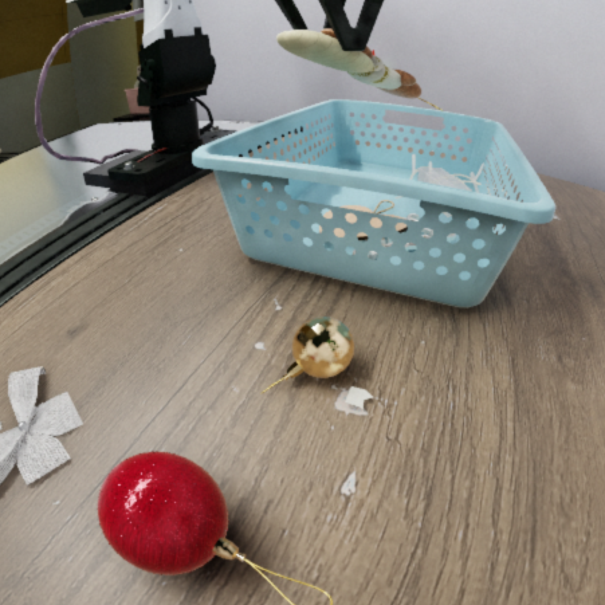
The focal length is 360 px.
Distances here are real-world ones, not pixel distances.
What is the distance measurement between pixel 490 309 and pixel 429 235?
92mm

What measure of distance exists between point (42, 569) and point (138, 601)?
0.144ft

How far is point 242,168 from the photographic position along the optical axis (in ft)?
0.623

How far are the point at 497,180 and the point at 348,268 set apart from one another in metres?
0.176

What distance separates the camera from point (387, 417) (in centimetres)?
15.8

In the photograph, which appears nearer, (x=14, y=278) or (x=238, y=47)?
(x=14, y=278)

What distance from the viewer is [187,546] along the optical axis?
0.084 m

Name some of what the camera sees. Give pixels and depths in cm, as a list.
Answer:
- red ball ornament (146, 511): 8.3 cm
- small gold ball ornament (332, 340): 16.2 cm
- light blue plastic basket (289, 203): 20.6 cm

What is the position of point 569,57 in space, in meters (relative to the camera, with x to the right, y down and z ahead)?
(0.443, -0.385, 0.371)

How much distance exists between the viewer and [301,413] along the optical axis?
0.530 ft

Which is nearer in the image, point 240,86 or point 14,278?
point 14,278

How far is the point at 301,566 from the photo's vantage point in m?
0.107

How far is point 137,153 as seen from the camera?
1.456ft

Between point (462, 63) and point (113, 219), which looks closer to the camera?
point (113, 219)

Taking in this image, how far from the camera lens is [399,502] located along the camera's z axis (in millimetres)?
126

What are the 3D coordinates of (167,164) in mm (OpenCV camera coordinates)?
(-156, -155, 369)

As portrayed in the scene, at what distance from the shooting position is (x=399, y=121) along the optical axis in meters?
0.570

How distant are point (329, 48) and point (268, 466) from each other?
0.742ft
